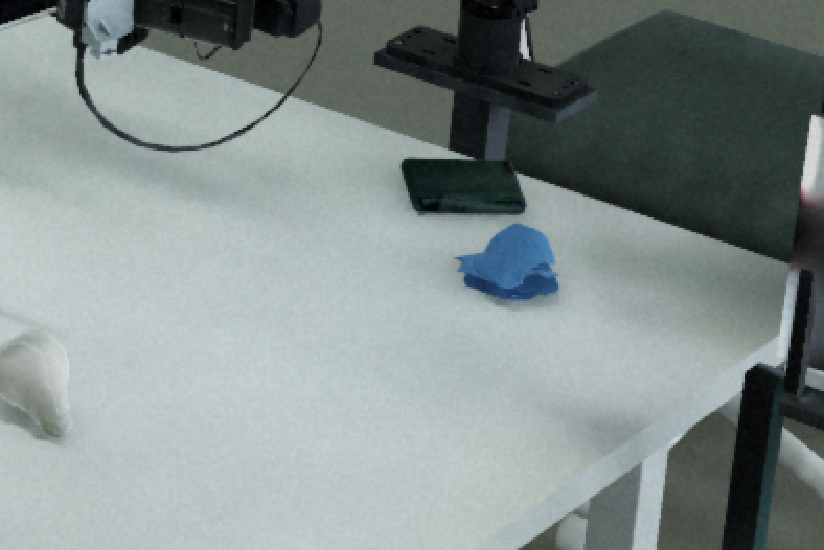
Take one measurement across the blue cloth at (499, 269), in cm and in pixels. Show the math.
True size ≈ 8.6 cm
Endpoints: (464, 281), (551, 252)
Size in pixels = √((551 - 464)² + (281 - 252)²) = 92 px
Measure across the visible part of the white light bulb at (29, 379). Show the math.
True size ≈ 7.5 cm
Endpoints: (26, 330), (32, 418)
Size in pixels = √((32 - 26)² + (418 - 330)²) = 88 px
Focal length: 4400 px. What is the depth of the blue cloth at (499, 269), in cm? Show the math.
Depth = focal length × true size / size in pixels = 4400 × 8.6 / 92 = 411.3 cm
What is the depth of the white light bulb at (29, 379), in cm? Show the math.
Depth = focal length × true size / size in pixels = 4400 × 7.5 / 88 = 375.0 cm
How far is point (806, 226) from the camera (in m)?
3.48
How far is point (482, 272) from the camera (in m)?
3.92
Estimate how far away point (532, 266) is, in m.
3.92
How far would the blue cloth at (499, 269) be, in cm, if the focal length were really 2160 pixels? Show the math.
Depth = focal length × true size / size in pixels = 2160 × 8.6 / 92 = 201.9 cm
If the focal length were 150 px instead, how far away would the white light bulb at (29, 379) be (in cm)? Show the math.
Depth = focal length × true size / size in pixels = 150 × 7.5 / 88 = 12.8 cm
